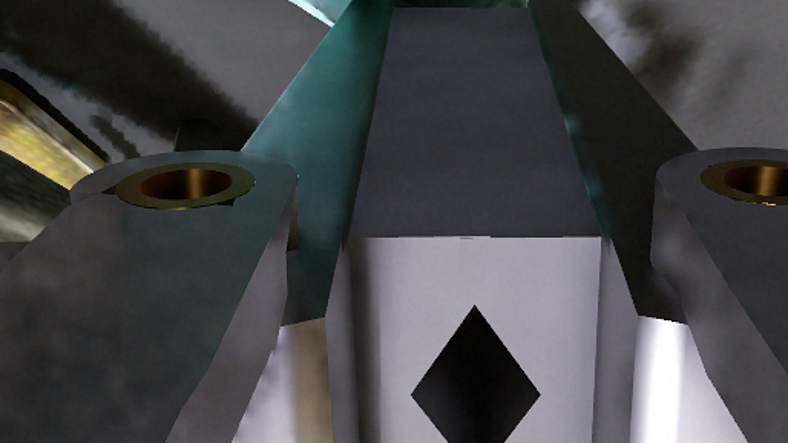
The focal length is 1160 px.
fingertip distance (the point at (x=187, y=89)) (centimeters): 5
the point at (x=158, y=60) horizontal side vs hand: left
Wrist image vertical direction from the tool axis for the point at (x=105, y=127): down
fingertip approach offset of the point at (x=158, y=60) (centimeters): 3
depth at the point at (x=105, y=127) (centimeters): 16
